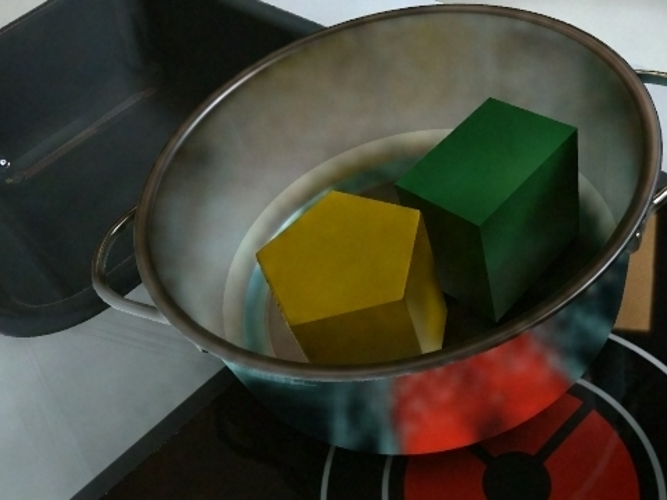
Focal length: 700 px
Depth to the spot at pixel 53,306, please. Reply in plain English. 232mm.
Quick one: depth of the yellow block at 374,297? Reply in plain English. Roughly 145mm from the viewpoint.
Tell me how far into the scene the green block at 482,254 sits, measured from the camera. Reply in plain English. About 160mm from the camera.
What's the camera's distance to the spot at pixel 353,411? Reply in plain English. I'd say 141mm.
What's the range from the camera to the spot at pixel 275,384? Reply in plain English. It's 142mm away.
How much distance lies between the yellow block at 374,297 and the spot at pixel 455,188, point to point? Reply in plain English. ~36mm
